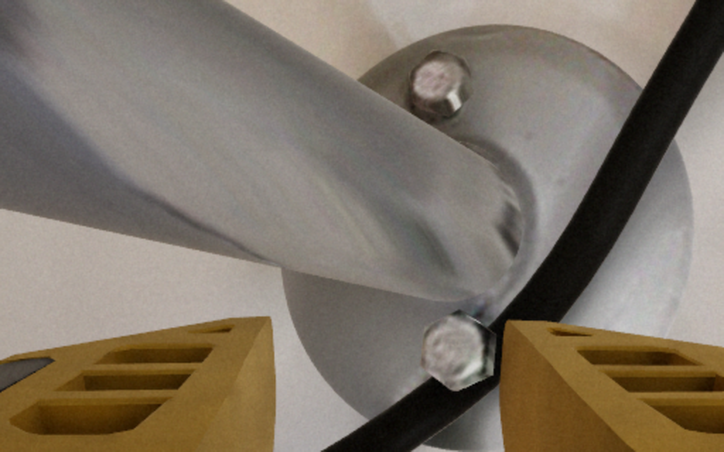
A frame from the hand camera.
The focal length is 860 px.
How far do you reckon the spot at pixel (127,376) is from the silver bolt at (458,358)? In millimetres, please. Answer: 56 millimetres
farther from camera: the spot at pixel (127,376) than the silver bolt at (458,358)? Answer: nope
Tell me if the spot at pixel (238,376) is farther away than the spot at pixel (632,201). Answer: nope
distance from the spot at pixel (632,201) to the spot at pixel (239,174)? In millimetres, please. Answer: 73 millimetres
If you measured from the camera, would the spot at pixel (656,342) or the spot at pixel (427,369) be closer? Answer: the spot at pixel (656,342)
